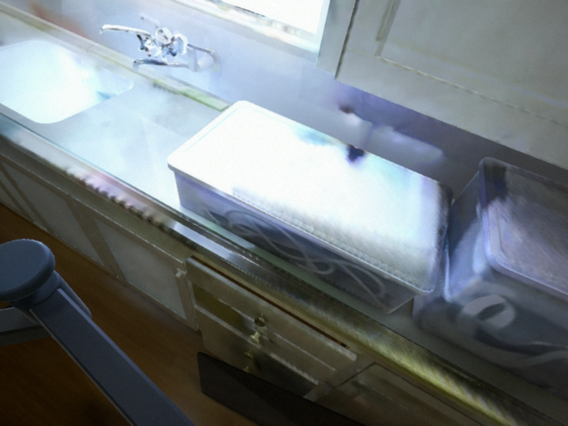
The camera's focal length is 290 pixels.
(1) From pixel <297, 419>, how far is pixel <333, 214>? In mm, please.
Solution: ~718 mm
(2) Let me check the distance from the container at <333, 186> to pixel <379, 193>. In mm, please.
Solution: ~103 mm
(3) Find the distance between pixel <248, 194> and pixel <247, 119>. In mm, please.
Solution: ~248 mm
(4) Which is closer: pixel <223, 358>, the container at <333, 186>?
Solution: The container at <333, 186>
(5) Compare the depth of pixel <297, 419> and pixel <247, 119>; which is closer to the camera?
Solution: Pixel <247, 119>
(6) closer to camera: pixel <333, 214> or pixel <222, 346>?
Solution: Pixel <333, 214>
